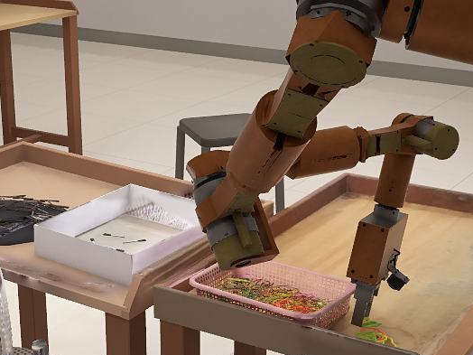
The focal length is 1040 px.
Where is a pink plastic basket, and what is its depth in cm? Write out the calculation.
Position in the image: (334, 303)
Opposite edges: (204, 270), (348, 307)
Size in the image = √((348 - 204)² + (307 - 270)²) = 149 px
True size ≈ 23.5 cm
Depth = focal length × true size / size in the image = 1040 × 23.5 / 149 = 164.0 cm
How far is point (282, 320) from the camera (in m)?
1.512
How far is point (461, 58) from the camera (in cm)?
95.0
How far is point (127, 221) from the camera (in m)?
2.004
